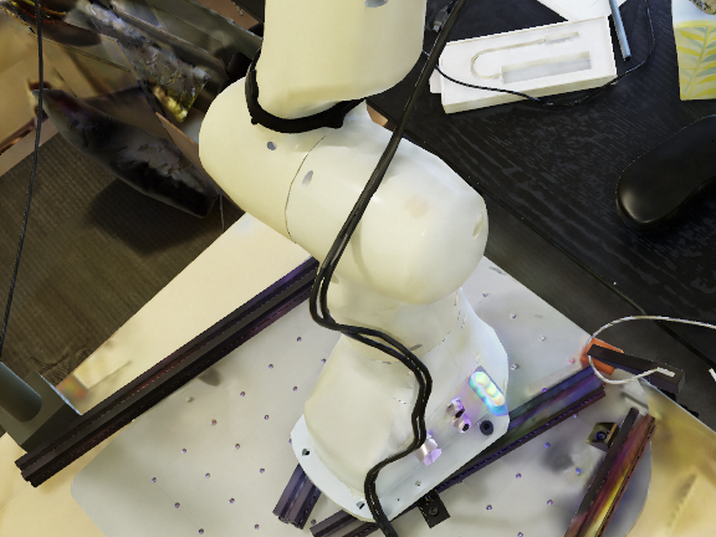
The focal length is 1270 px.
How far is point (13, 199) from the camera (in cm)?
252.7
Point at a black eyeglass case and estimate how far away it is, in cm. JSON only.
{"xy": [658, 183], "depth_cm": 132.9}
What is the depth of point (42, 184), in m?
2.533
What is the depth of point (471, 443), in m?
1.175
